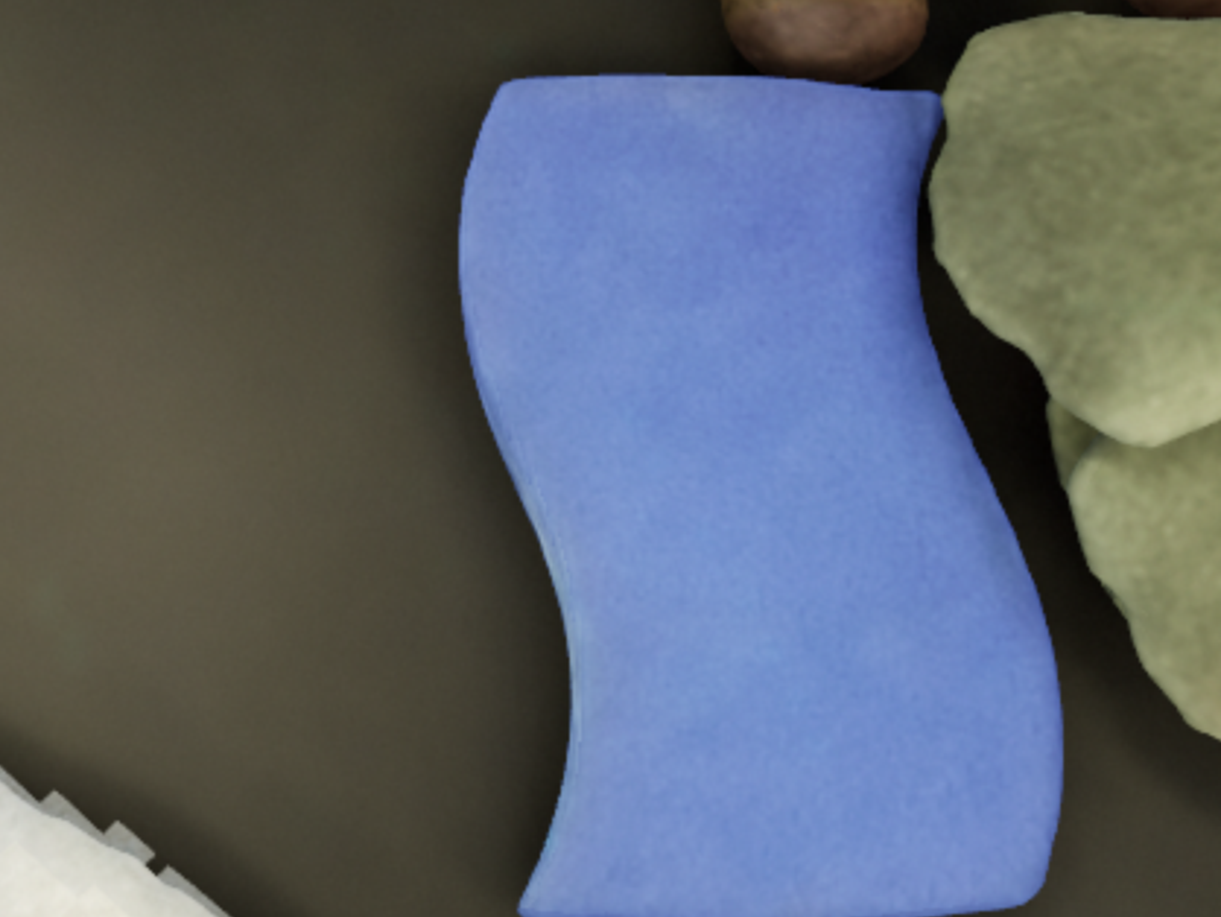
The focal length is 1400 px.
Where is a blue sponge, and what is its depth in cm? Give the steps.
Position in the image: (673, 238)
Edge pixels: (529, 518), (987, 475)
Size in pixels = √((987 − 529)² + (518 − 475)²) = 460 px
Real size ≈ 6.1 cm
Depth = focal length × real size ÷ size in pixels = 1400 × 6.1 ÷ 460 = 18.6 cm
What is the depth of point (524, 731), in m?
0.188
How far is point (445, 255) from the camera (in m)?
0.206
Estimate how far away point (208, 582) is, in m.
0.187
